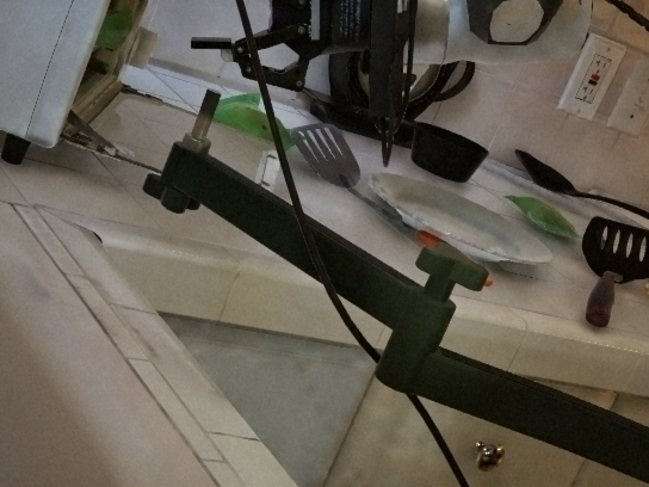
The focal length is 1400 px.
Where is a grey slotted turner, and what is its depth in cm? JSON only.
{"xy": [347, 173], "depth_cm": 148.4}
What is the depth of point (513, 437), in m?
1.342
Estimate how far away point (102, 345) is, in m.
0.819
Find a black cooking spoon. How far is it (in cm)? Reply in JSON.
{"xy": [550, 177], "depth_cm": 200.9}
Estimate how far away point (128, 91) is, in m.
1.333
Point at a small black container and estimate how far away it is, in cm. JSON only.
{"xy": [459, 165], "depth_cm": 174.0}
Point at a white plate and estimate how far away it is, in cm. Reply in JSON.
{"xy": [501, 241], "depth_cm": 150.1}
